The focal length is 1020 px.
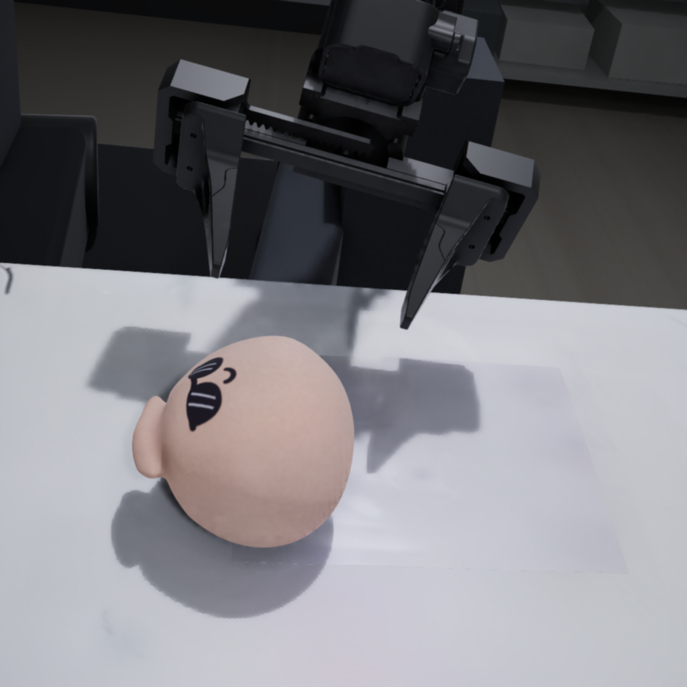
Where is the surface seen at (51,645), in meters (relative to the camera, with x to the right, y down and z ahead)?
(-0.109, 0.112, 0.380)

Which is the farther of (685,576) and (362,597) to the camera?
(685,576)

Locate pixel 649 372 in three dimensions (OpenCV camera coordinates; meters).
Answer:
(0.176, 0.016, 0.585)

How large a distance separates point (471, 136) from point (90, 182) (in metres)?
0.431

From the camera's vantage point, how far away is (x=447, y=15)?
1.502 feet

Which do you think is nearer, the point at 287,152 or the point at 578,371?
the point at 287,152

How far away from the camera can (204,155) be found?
49.3 cm

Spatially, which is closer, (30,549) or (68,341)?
(30,549)

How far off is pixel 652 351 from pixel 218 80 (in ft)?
0.986

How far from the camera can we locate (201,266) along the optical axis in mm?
1204

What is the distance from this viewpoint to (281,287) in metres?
0.615

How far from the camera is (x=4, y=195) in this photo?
1031mm

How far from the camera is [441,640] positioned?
1.325ft

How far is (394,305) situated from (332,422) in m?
0.215

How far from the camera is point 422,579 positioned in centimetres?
43.0

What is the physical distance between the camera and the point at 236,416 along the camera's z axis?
1.294 feet

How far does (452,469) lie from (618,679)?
12.9 cm

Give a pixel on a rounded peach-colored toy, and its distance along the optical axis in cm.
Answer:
(271, 441), 39.1 cm
